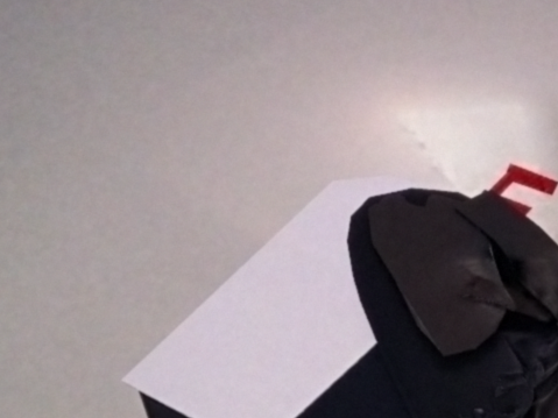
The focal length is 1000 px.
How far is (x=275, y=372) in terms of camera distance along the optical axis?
123.5cm

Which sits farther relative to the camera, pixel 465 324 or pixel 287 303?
pixel 287 303

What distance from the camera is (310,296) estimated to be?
1.324 m

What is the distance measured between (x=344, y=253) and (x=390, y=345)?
0.195m

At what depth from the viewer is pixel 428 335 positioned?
1.186 meters

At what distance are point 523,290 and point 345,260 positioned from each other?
265mm

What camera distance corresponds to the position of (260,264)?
1385 millimetres

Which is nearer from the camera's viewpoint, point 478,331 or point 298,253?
point 478,331

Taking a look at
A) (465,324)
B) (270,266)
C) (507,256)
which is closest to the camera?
(465,324)

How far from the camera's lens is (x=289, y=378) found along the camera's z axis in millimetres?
1223

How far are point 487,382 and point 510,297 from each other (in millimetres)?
133

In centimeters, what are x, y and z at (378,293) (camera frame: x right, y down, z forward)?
(12.7, 11.0, 128.6)

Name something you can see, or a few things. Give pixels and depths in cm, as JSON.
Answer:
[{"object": "black jacket", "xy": [456, 326], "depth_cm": 117.1}]

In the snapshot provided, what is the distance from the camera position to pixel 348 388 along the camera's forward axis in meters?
1.203

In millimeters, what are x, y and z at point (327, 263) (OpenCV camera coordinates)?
(67, 75, 1367)

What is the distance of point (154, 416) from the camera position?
4.139 feet

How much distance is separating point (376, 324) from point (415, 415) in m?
0.148

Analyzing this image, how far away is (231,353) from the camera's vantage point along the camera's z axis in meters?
1.269
